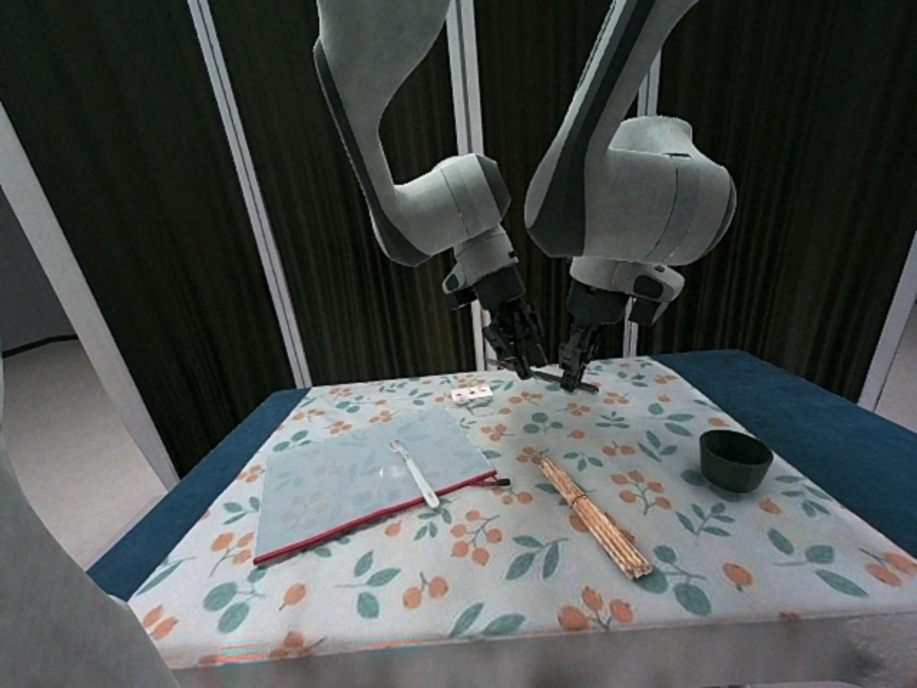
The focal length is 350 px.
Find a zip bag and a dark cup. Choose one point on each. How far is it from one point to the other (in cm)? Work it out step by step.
Zip bag: at (324, 488), depth: about 54.2 cm
Dark cup: at (740, 452), depth: about 49.5 cm
Difference in the image plane: about 60.2 cm
Depth difference = 54.2 - 49.5 = 4.7 cm
Straight-line distance = sqrt(difference in the image plane^2 + depth difference^2) = sqrt(60.2^2 + 4.7^2) = 60.4 cm
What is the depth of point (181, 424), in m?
1.07
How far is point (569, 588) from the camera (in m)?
0.37
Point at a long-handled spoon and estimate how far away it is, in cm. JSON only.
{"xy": [421, 480], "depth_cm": 52.5}
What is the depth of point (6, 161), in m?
0.78
